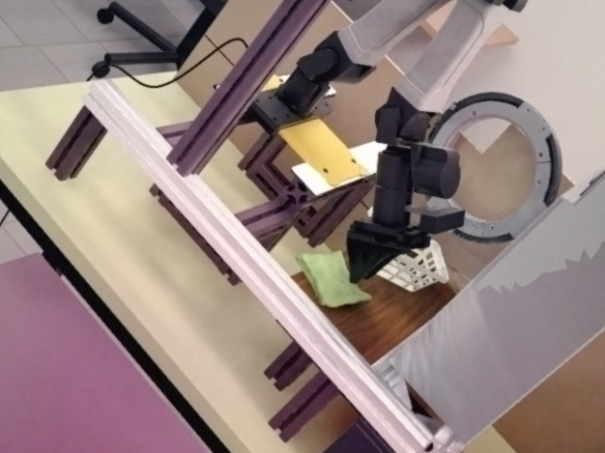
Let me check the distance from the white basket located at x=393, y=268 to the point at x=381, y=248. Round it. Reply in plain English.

The segment joining the white basket located at x=393, y=268 and the point at x=381, y=248 has a length of 0.2m.

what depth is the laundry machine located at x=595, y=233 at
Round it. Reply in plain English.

The distance from the camera to the laundry machine located at x=595, y=233 is 1.2m.

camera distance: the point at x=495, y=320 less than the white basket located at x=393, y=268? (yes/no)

Yes.

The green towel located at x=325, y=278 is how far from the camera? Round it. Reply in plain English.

The distance between the lens and the green towel located at x=325, y=278 is 1.5m.

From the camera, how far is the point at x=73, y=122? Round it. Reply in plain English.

The range from the camera to the point at x=73, y=122 is 1.5m.

